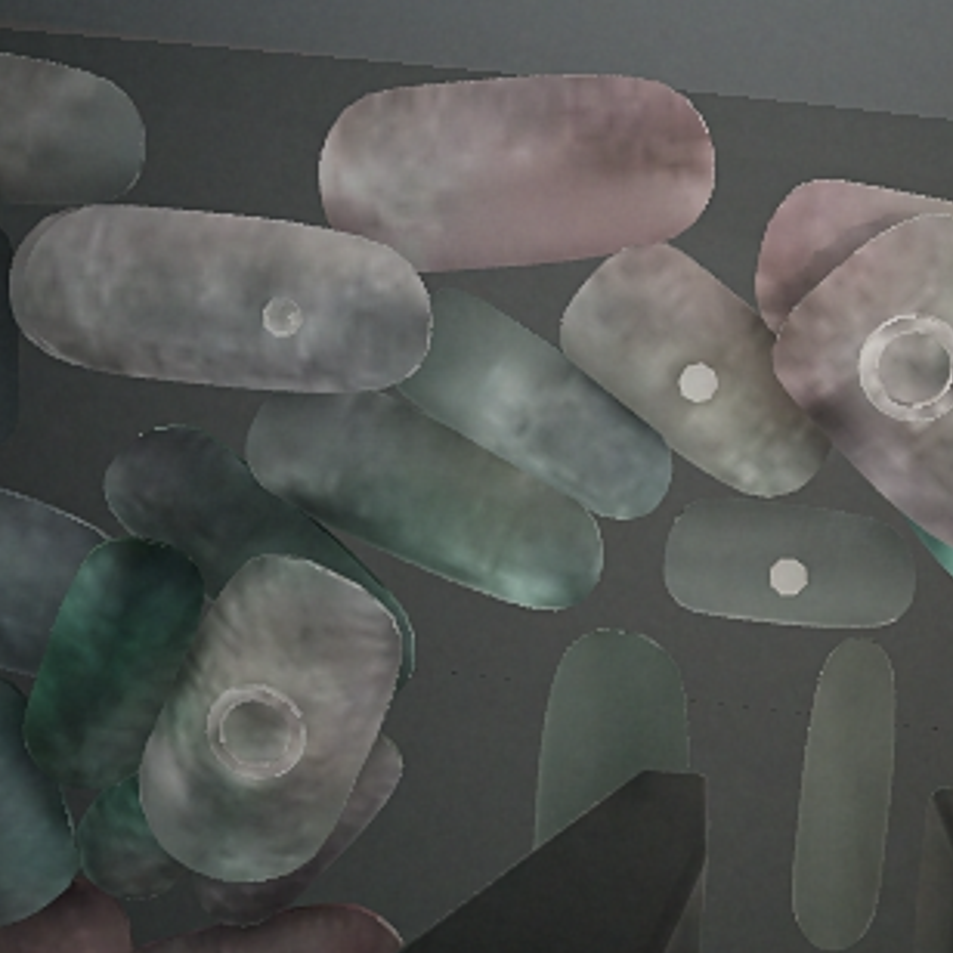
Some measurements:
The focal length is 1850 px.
In reality, the pale pink rounded slab at pixel x=592, y=190 is 1.2 cm wide.
Along its longest axis, the pale pink rounded slab at pixel x=592, y=190 measures 2.4 cm.
